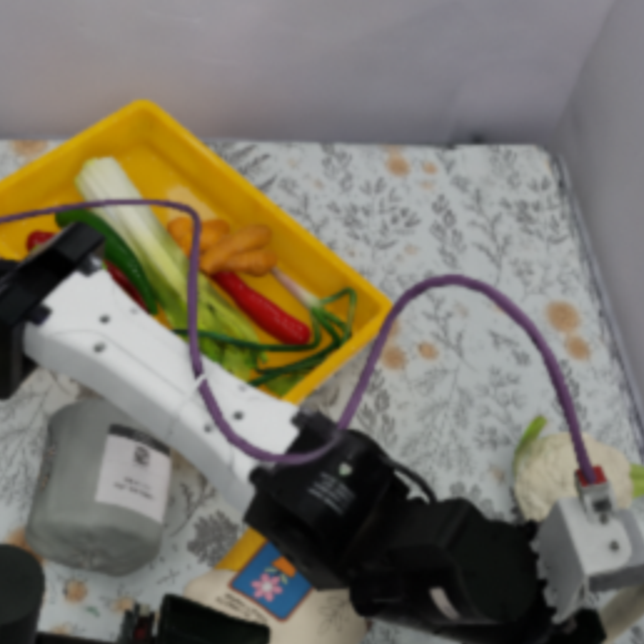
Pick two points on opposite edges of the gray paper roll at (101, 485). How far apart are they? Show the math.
Actual size ≈ 10.9 cm
Endpoints: (40, 472), (169, 500)
Apparent size = sqrt((169 - 40)^2 + (500 - 472)^2) = 132 px
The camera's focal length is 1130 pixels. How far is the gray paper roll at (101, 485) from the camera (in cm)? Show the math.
Depth = focal length * actual size / apparent size = 1130 * 10.9 / 132 = 93.3 cm
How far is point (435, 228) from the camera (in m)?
1.27
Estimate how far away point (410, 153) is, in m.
1.33
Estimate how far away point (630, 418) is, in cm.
117.5
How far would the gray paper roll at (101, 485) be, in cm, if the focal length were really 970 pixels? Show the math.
Depth = focal length * actual size / apparent size = 970 * 10.9 / 132 = 80.1 cm
